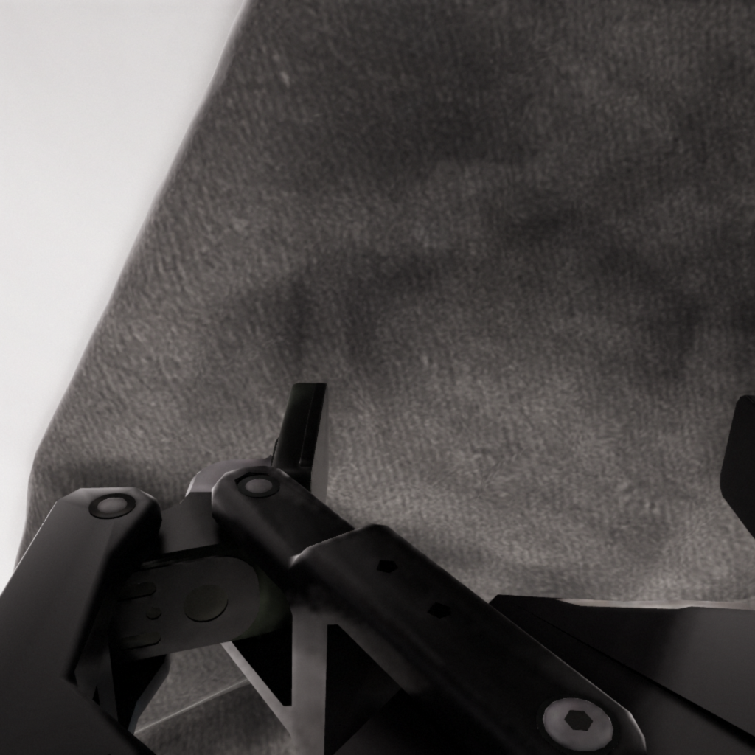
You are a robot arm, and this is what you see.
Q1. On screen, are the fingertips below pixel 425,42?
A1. Yes.

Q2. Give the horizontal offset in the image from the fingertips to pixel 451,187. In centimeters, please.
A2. 1.4 left

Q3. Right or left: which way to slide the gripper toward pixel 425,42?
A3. left

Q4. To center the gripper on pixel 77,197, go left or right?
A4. left

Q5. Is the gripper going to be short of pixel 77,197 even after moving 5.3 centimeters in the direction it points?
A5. No.

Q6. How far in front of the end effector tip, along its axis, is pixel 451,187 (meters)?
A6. 0.012

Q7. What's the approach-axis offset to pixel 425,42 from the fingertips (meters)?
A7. 0.008

